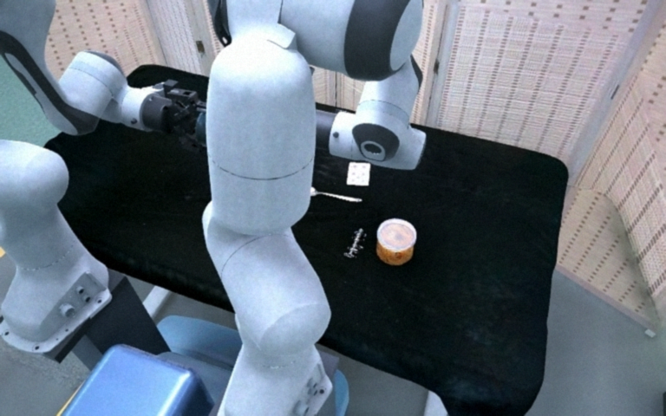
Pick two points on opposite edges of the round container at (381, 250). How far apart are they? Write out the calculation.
Real span: about 7.9 cm
Opposite edges: (376, 250), (411, 255)
Span in pixels = sqrt((411 - 376)^2 + (255 - 250)^2) = 35 px
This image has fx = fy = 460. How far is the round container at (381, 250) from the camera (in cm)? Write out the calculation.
Distance = focal length * real span / span in pixels = 460 * 7.9 / 35 = 103.8 cm
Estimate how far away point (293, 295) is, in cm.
52.2
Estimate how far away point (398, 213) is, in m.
1.141
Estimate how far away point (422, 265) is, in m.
1.033
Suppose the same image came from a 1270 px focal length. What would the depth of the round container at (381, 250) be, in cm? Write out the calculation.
Distance = focal length * real span / span in pixels = 1270 * 7.9 / 35 = 286.7 cm
